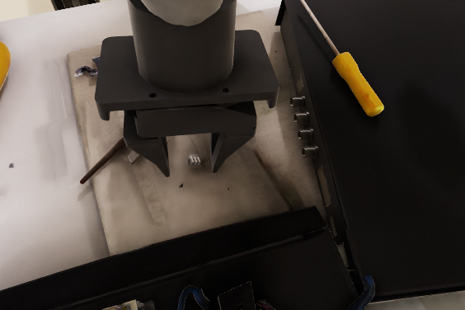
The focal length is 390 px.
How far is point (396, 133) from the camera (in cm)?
29.4
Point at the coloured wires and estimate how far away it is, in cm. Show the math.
Location: (242, 307)
Opposite edges: (220, 308), (254, 301)
Span in pixels = sqrt((254 - 220)**2 + (308 - 301)**2) = 35 px
Physical span ~ 2.0 cm
Distance from the camera = focal length * physical span / span in pixels = 390 * 2.0 / 35 = 22.3 cm
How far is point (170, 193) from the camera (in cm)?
30.4
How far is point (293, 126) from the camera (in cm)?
34.0
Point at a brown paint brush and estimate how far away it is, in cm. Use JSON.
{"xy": [101, 162], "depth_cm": 30.8}
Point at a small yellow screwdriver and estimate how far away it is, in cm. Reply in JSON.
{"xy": [355, 84], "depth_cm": 29.9}
